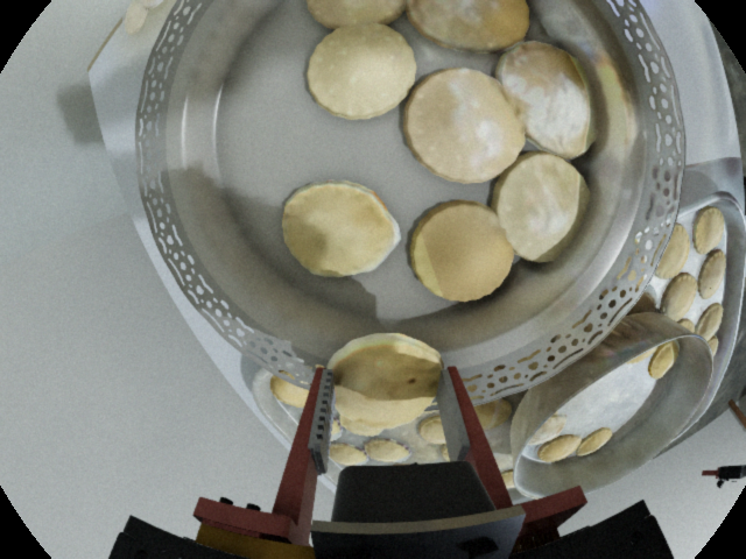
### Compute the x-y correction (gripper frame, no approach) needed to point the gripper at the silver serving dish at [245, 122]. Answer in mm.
left 73; up 115

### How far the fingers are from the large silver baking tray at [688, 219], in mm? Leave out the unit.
311

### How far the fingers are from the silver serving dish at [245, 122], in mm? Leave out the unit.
148

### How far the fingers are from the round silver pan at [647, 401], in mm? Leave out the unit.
361

